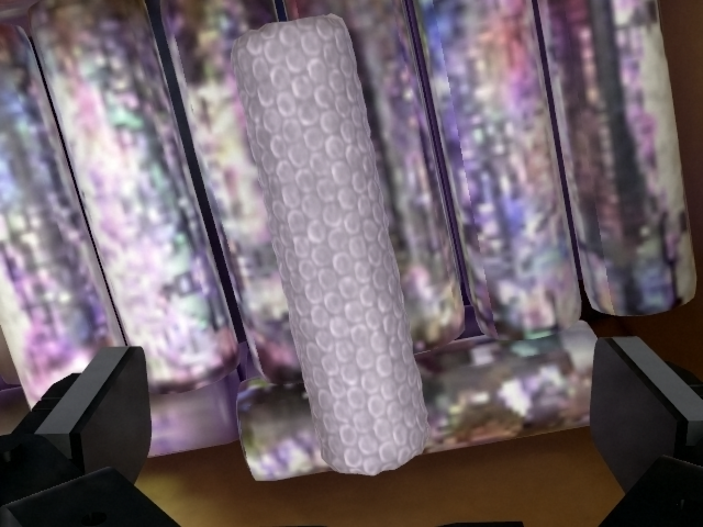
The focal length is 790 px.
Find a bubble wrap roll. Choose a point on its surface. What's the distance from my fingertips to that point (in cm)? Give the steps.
Where the fingertips would meet: at (369, 375), depth: about 15.7 cm
Bubble wrap roll: at (336, 168), depth: about 40.9 cm
Ahead = object depth - fingertip depth = 40.9 - 15.7 = 25.2 cm
Right of the fingertips: about -1.1 cm
Down from the fingertips: about -7.2 cm
Straight-line distance = sqrt(ahead^2 + right^2 + down^2) = sqrt(25.2^2 + (-1.1)^2 + (-7.2)^2) = 26.2 cm
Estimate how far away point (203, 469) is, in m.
0.62
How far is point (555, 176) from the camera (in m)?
0.48
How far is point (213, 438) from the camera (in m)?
0.58
